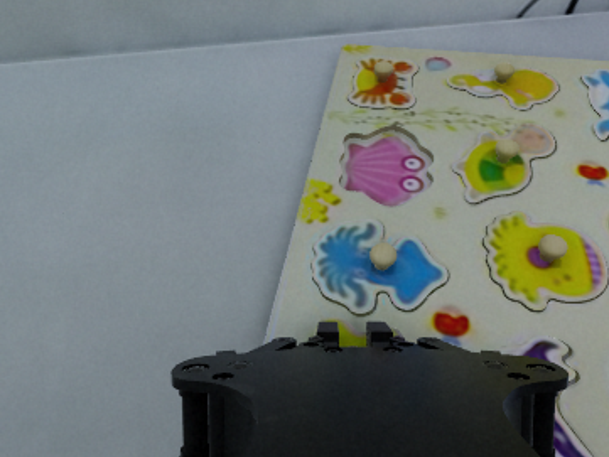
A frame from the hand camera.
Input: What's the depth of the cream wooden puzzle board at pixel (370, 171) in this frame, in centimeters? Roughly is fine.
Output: 26 cm
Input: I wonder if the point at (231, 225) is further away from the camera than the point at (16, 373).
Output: yes
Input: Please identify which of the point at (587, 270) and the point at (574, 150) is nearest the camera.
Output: the point at (587, 270)
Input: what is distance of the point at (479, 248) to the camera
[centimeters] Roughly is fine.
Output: 22 cm
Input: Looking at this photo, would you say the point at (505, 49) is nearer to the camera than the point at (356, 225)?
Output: no
